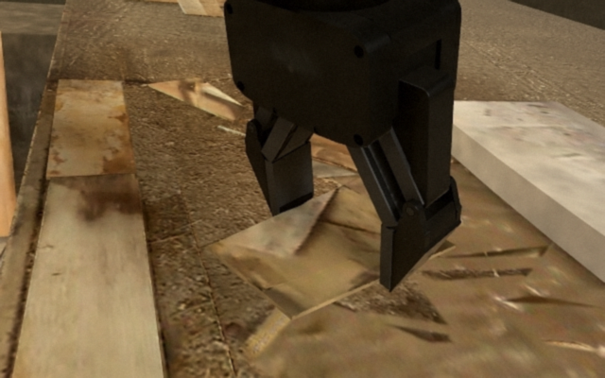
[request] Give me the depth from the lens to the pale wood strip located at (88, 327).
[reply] 11.0 inches
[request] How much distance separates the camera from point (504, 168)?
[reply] 18.3 inches
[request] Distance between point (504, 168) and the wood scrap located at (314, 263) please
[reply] 10.2 inches
